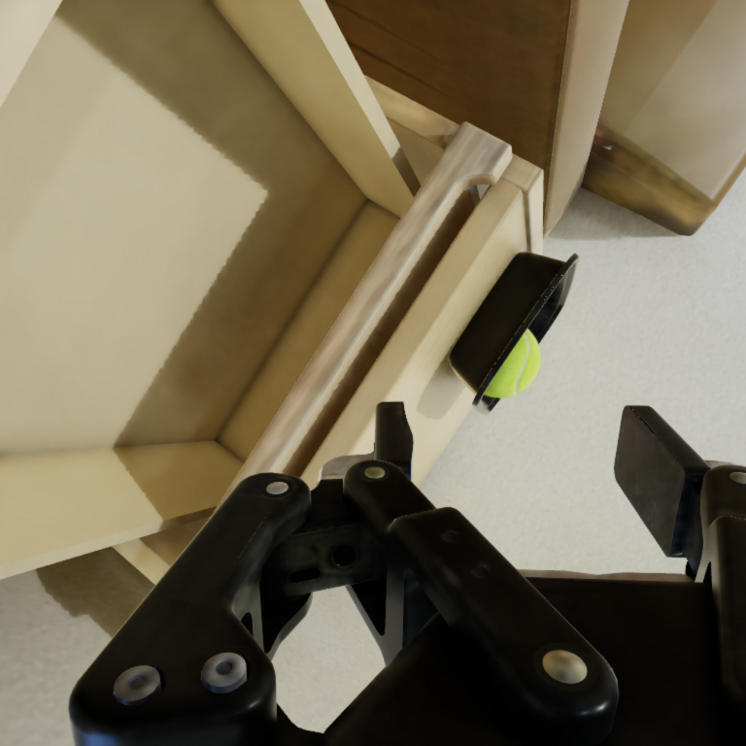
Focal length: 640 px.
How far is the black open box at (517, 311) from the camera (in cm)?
50.8
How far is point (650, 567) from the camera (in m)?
0.870
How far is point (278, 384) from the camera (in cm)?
67.2
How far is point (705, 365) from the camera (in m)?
0.872
